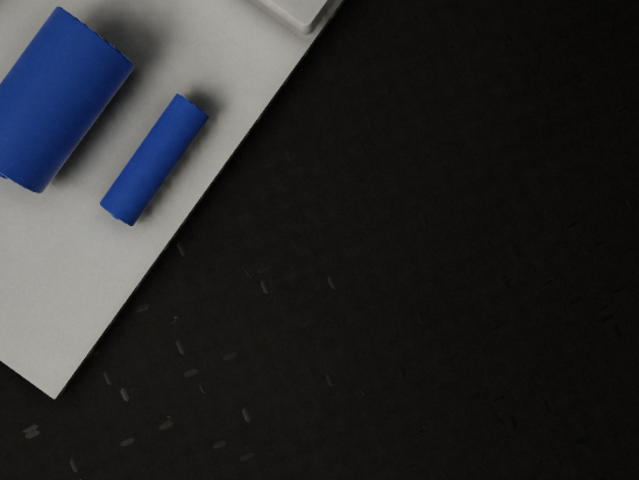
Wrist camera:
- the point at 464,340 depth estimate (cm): 32.6
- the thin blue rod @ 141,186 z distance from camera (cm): 30.4
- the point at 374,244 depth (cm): 32.6
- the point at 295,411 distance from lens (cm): 32.5
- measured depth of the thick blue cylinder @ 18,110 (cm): 28.5
